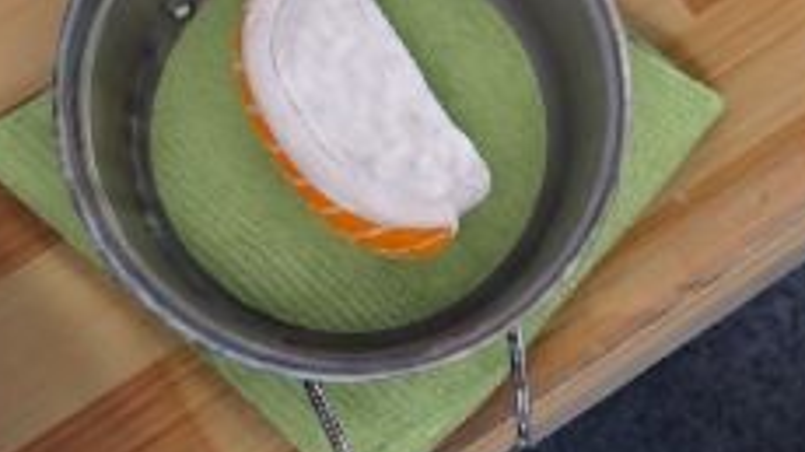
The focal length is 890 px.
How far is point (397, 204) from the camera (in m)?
0.15
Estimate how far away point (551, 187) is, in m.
0.18
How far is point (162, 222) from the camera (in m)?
0.17
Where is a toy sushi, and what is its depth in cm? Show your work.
Position in the image: (334, 99)
Opposite edges: (276, 163), (416, 67)
Size in the image = sqrt((416 - 276)**2 + (163 - 67)**2) = 170 px
Physical size ~ 2.9 cm
Distance = focal length * physical size / size in the image = 890 * 2.9 / 170 = 15.2 cm
